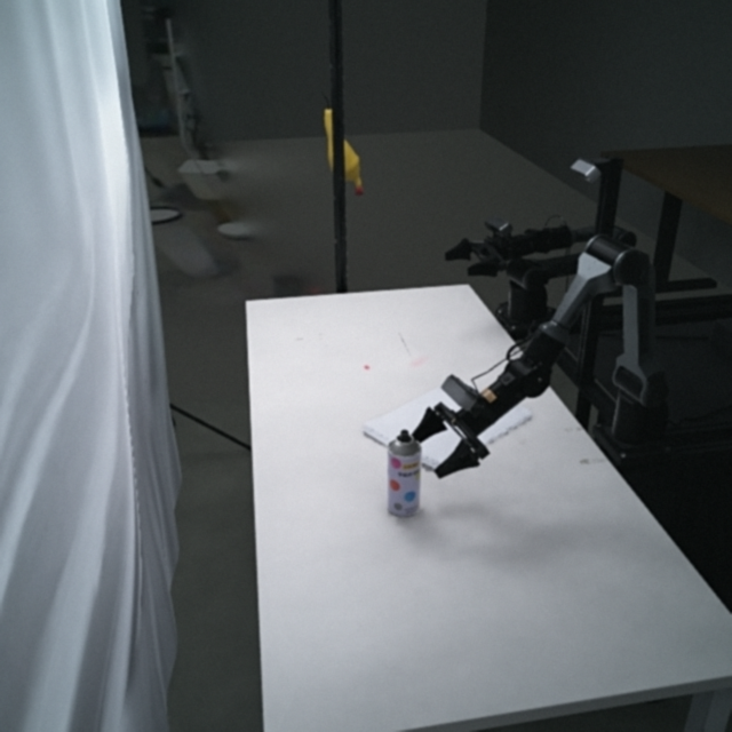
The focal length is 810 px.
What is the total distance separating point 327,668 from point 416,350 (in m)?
1.009

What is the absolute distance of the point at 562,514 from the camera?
143.9cm

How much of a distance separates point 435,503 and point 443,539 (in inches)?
3.87

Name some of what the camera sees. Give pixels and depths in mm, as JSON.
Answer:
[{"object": "spray can", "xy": [405, 477], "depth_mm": 1388}]

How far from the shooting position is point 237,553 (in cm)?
247.1

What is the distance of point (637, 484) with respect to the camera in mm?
2018

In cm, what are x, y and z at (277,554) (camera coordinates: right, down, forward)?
(-14.8, 31.5, 135.1)

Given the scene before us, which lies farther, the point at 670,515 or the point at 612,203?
the point at 670,515

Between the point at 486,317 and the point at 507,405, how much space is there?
0.813m

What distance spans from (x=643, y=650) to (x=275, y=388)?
0.985 m

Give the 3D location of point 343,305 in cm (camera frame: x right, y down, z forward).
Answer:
(-6.3, -16.8, 226.3)

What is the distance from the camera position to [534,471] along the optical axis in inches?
61.17

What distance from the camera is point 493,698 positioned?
3.581ft

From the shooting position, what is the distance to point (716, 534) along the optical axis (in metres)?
1.934

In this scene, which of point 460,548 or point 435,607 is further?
point 460,548

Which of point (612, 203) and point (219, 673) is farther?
point (219, 673)

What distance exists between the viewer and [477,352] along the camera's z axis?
200.1 centimetres

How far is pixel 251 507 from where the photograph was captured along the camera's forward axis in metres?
2.670
